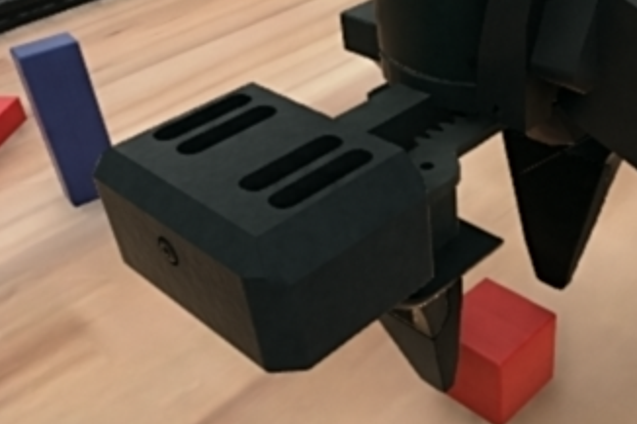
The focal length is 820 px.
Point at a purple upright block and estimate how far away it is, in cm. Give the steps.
Location: (83, 139)
Opposite edges: (39, 129), (99, 106)
Apparent size = √((99 − 39)² + (129 − 106)²) = 64 px
Real size ≈ 2.7 cm
Depth = focal length × real size ÷ apparent size = 820 × 2.7 ÷ 64 = 34.6 cm
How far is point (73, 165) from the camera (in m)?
0.369
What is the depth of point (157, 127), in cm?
16.3
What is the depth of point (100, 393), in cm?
28.5
